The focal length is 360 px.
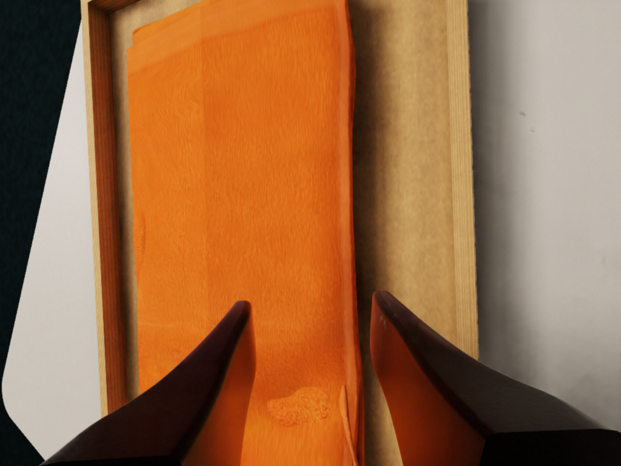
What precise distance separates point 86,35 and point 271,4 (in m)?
0.17

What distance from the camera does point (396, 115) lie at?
183 millimetres

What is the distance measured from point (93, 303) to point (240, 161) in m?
0.21

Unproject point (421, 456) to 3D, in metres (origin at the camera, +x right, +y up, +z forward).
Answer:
(0.024, -0.049, 0.078)

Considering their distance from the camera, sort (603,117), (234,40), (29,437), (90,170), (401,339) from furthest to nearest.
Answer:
1. (29,437)
2. (90,170)
3. (234,40)
4. (603,117)
5. (401,339)

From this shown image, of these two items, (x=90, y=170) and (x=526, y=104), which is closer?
(x=526, y=104)

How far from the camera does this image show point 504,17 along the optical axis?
0.17m

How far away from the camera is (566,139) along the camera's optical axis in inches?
6.26

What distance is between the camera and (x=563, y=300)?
6.35 inches

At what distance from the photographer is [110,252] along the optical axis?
0.891 ft

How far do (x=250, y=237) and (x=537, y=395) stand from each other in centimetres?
15.0

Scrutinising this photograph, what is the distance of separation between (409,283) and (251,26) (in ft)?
0.52

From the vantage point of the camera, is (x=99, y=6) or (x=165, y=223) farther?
(x=99, y=6)

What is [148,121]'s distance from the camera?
23.4cm

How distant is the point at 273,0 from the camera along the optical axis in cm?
18.2

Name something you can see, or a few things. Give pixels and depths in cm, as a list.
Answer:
- wooden tray wall (102, 162): 26.8 cm

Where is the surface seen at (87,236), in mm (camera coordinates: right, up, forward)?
(-193, -3, 310)

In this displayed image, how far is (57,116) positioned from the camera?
5.122 feet
